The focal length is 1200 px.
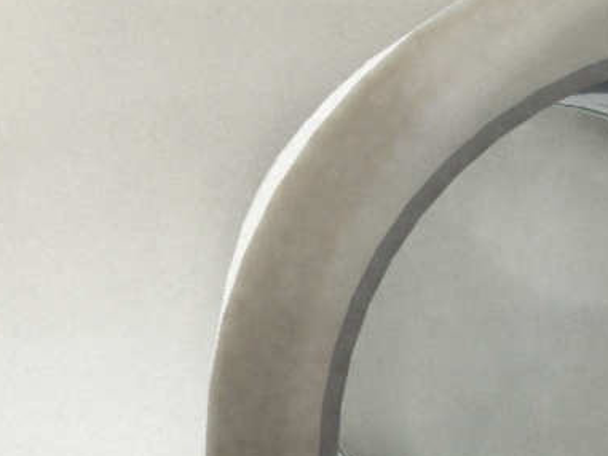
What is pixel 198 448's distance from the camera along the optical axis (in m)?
0.21

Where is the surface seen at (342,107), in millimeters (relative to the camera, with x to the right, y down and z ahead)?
(4, -12, 118)

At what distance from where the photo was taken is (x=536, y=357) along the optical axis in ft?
0.71

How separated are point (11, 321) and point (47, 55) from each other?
48 mm

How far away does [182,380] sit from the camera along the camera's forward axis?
21.3cm

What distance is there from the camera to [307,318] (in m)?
0.12

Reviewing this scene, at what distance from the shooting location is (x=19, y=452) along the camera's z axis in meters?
0.21

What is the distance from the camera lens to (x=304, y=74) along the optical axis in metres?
0.21

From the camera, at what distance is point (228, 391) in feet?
0.39

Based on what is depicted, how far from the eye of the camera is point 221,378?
0.391 ft

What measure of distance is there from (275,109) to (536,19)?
0.10m

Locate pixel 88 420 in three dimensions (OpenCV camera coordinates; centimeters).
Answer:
(-3.9, 3.5, 21.3)

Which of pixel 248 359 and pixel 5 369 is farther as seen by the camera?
pixel 5 369

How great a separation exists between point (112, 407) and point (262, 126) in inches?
2.25

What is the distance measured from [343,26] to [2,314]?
79mm

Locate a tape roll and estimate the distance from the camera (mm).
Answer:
(367, 134), 118 mm

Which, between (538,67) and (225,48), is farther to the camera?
(225,48)

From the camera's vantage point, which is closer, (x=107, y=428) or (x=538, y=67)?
(x=538, y=67)
